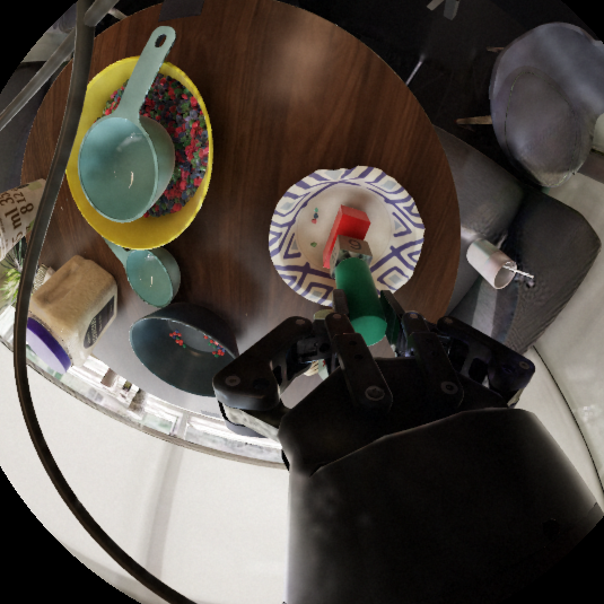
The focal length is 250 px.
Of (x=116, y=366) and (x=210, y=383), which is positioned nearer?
(x=210, y=383)

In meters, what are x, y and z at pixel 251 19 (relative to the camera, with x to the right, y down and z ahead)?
(-0.053, -0.246, 0.121)

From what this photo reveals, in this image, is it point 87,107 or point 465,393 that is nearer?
point 465,393

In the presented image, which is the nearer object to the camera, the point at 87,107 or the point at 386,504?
the point at 386,504

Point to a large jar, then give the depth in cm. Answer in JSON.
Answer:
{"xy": [75, 311], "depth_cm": 23.8}

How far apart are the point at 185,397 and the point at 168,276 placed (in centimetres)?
39.6

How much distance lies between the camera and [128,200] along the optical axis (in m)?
0.19

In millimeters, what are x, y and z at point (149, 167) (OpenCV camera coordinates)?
(-145, -121, 185)

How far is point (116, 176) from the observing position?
0.582ft

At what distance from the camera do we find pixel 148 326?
1.068ft

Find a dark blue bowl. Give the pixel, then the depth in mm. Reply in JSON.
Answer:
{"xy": [189, 369], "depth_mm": 385}

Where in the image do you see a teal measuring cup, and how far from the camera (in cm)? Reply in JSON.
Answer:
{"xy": [139, 168], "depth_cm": 18.5}

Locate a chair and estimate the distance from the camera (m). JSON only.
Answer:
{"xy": [544, 139], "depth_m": 0.503}

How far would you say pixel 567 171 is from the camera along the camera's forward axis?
1.781 feet

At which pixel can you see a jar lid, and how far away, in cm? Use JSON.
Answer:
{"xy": [51, 358], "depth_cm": 21.8}

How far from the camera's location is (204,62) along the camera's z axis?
5.84 inches

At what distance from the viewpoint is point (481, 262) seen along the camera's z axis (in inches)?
34.35

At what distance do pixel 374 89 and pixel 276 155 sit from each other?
0.365 feet

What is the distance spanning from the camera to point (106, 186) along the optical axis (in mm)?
171

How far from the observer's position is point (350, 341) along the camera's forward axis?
97 millimetres

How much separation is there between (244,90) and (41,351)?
0.40m

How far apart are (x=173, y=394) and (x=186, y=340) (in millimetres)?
244
